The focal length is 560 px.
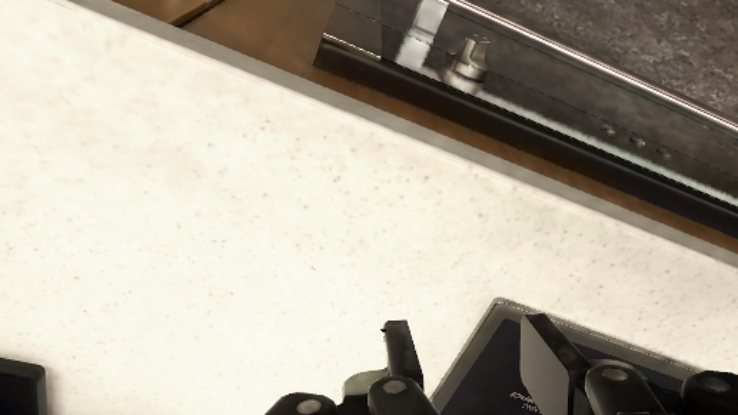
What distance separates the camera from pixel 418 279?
325 millimetres

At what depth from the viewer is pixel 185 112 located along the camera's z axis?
28.1 cm

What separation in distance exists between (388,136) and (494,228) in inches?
3.09

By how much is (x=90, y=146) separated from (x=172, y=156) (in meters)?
0.04

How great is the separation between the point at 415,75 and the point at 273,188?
0.531 ft

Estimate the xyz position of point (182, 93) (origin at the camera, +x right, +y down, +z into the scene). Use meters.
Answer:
(-0.091, -0.055, 0.277)

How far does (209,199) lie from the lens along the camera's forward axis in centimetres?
30.3

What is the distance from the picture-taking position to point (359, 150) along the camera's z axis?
29.0 cm

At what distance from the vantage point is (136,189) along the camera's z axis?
0.30 m

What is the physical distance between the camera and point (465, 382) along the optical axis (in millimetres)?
354

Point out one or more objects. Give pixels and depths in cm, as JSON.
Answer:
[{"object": "oven knob", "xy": [459, 62], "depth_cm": 45.3}]

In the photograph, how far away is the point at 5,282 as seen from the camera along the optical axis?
1.077 ft

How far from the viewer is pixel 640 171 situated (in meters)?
0.44

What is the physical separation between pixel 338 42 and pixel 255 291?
0.18m

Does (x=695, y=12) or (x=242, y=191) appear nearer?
(x=242, y=191)

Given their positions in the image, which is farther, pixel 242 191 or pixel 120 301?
pixel 120 301

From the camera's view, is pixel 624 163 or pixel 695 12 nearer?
pixel 624 163

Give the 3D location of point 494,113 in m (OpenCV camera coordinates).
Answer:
(0.092, -0.068, 0.422)
